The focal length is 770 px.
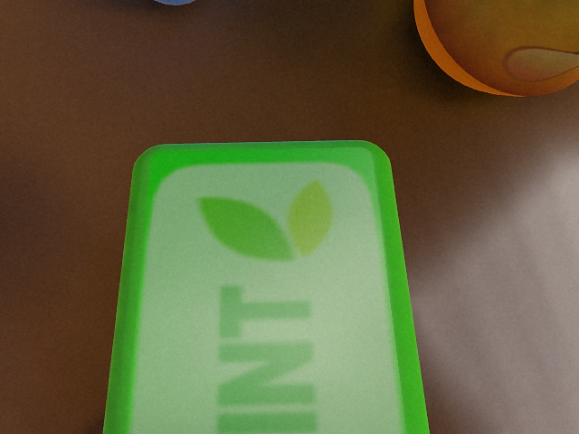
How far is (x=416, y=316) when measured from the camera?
0.827 feet

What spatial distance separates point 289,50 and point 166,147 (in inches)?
4.68

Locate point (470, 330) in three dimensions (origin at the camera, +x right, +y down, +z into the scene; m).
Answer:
(0.060, 0.038, 0.257)

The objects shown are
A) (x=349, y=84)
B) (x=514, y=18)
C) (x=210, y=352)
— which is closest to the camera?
(x=210, y=352)

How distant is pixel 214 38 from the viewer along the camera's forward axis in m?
0.242

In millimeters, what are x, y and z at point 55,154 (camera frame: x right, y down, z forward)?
(-69, -18, 227)

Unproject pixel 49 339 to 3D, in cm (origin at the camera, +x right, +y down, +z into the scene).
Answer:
(-6.9, 3.5, 22.2)

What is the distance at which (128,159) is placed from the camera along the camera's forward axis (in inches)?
9.15

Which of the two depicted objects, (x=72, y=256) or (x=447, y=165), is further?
(x=447, y=165)

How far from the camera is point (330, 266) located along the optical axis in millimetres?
124

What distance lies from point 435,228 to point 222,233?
0.142m

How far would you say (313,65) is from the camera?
0.821 ft

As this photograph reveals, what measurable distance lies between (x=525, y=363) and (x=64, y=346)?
5.88 inches

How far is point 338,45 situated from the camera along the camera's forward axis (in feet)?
0.830

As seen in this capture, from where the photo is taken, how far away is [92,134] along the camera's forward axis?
0.230 meters

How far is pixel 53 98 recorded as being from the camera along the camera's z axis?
228mm

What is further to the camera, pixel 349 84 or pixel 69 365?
pixel 349 84

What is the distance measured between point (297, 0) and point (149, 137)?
2.61 inches

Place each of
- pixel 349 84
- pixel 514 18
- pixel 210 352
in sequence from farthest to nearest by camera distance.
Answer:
pixel 349 84, pixel 514 18, pixel 210 352

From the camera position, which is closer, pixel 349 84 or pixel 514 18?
pixel 514 18

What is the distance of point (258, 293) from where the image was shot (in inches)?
4.77

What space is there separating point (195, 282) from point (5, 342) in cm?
11.9
